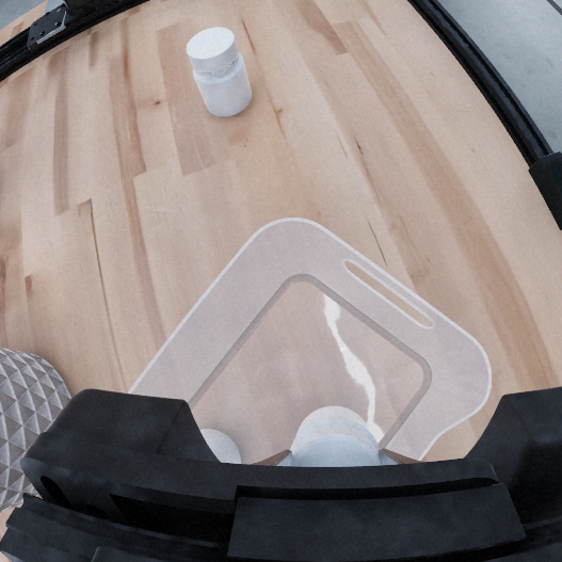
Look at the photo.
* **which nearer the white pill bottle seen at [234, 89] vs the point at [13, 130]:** white pill bottle seen at [234, 89]
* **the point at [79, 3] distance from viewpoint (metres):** 0.34
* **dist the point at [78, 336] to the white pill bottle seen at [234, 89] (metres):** 0.23
